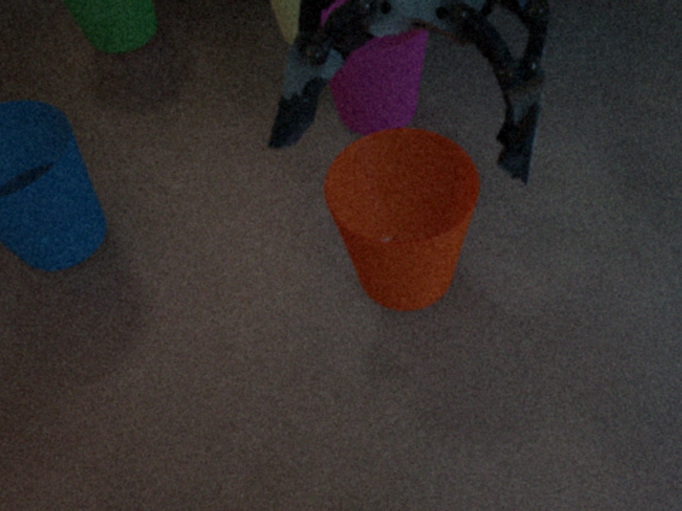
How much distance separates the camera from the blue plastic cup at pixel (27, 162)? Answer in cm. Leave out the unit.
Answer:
44.1
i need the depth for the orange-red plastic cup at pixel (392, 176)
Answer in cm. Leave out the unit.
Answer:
38.9
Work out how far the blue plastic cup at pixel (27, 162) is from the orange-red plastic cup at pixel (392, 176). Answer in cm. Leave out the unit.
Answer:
23.4
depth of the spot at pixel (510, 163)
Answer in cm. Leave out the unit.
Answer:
29.1
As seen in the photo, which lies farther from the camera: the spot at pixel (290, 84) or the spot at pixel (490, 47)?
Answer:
spot at pixel (290, 84)
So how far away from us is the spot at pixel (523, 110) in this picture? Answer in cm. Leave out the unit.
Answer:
28.6
